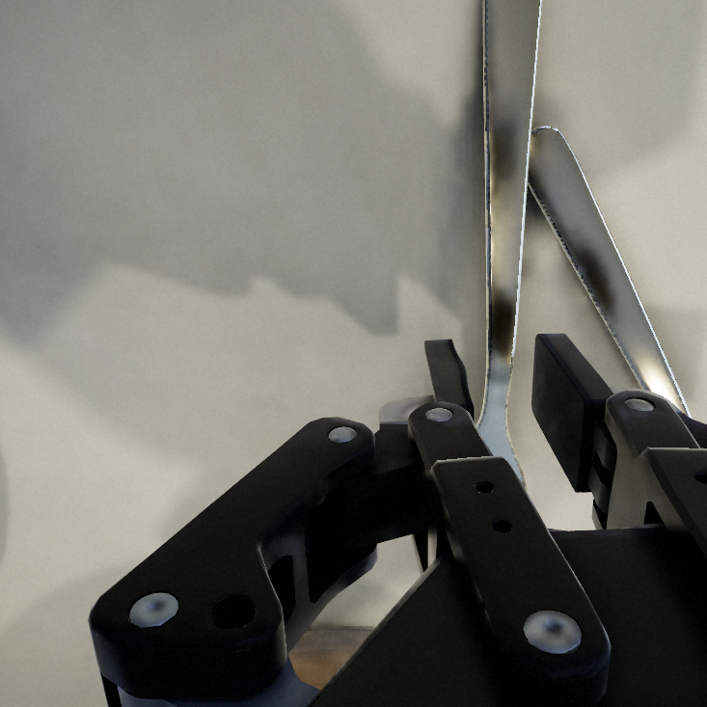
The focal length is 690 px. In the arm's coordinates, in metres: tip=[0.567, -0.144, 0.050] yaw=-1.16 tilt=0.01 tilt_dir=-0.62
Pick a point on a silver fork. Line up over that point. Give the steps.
Silver fork: pixel (503, 39)
Where the gripper would land: (472, 331)
Error right in the picture: about 0.004 m
Error up in the picture: about 0.078 m
Picture right, in the arm's axes = (cos(yaw), sin(yaw)) = (cos(-1.16), sin(-1.16)) = (0.399, -0.917)
Picture up, in the arm's axes = (-sin(yaw), cos(yaw)) = (0.917, 0.399)
Move = error right * picture right + error up * picture up = 0.004 * (0.399, -0.917) + 0.078 * (0.917, 0.399) = (0.073, 0.027) m
Target = tip + move = (0.567, -0.144) + (0.073, 0.027) = (0.640, -0.117) m
Length of the move = sqrt(0.073^2 + 0.027^2) = 0.078 m
Already lined up (within 0.02 m)? 0.078 >= 0.02, so no
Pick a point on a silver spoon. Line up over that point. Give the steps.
Silver spoon: pixel (619, 306)
Where the gripper would land: (472, 331)
Error right in the picture: about 0.039 m
Error up in the picture: about 0.008 m
Picture right, in the arm's axes = (cos(yaw), sin(yaw)) = (cos(-1.16), sin(-1.16)) = (0.399, -0.917)
Picture up, in the arm's axes = (-sin(yaw), cos(yaw)) = (0.917, 0.399)
Move = error right * picture right + error up * picture up = 0.039 * (0.399, -0.917) + 0.008 * (0.917, 0.399) = (0.023, -0.033) m
Target = tip + move = (0.567, -0.144) + (0.023, -0.033) = (0.590, -0.177) m
Length of the move = sqrt(0.023^2 + (-0.033)^2) = 0.040 m
Already lined up (within 0.02 m)? 0.040 >= 0.02, so no
